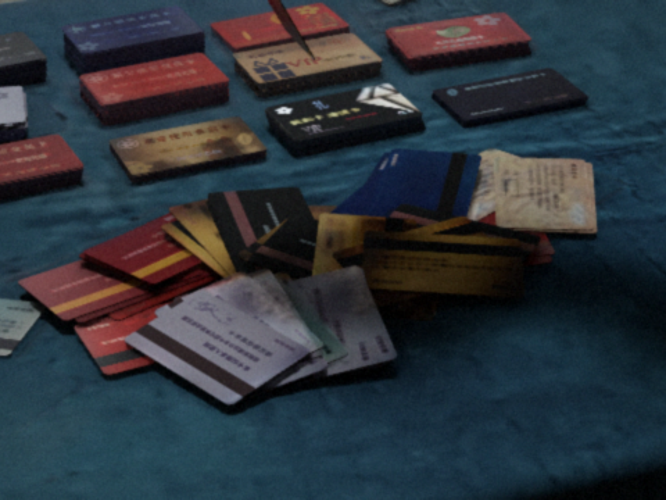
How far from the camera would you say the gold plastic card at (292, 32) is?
That's 39.6 in.
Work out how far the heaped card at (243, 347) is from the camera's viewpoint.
The heaped card at (243, 347) sits about 37.7 in away.
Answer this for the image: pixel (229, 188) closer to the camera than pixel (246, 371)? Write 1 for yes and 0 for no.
0
